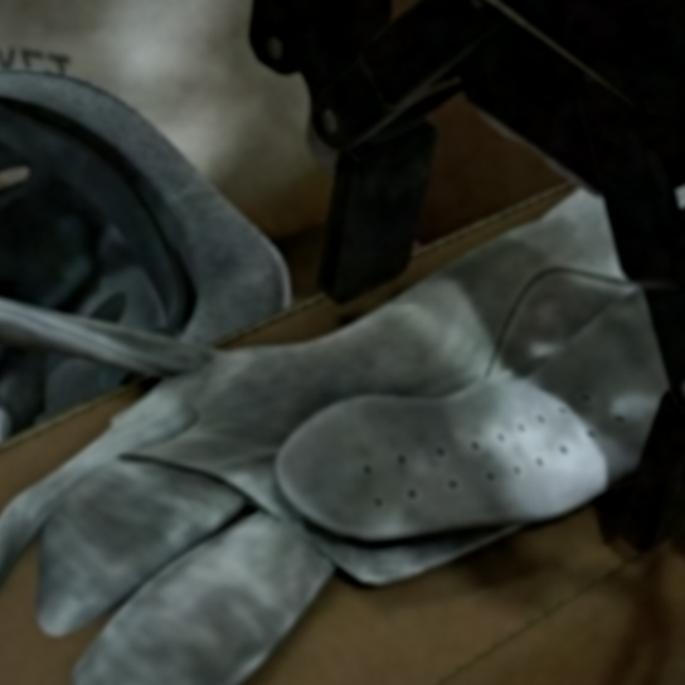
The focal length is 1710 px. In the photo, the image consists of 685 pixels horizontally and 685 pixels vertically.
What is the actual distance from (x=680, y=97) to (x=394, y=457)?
160 mm

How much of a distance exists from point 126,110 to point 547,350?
27.6cm

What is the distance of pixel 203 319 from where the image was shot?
521mm

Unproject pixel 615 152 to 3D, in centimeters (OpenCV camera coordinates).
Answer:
(4.2, -2.9, 26.6)

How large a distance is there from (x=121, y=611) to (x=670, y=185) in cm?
11.5

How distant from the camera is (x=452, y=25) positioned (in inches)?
11.19

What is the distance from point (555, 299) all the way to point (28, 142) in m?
0.266

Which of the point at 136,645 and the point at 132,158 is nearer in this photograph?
the point at 136,645

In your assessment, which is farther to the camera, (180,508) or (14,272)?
(14,272)

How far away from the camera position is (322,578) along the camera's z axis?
30.0cm

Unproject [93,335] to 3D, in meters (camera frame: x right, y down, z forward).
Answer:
(-0.048, -0.001, 0.331)

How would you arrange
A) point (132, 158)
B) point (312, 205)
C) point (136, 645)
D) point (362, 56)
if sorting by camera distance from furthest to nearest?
1. point (312, 205)
2. point (132, 158)
3. point (362, 56)
4. point (136, 645)

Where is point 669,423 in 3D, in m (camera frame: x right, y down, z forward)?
(0.055, 0.014, 0.291)

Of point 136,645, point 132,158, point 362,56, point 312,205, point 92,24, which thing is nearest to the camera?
point 136,645

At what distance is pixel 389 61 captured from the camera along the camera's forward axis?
30.0 cm

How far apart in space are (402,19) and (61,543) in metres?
0.109

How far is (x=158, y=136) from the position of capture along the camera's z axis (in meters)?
0.585

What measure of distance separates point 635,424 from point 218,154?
39.1 cm

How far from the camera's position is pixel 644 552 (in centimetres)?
31.0

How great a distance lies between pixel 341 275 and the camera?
0.349 meters

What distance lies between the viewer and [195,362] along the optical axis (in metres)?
0.333

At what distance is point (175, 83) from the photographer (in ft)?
2.261

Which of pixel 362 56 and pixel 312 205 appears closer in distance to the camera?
pixel 362 56
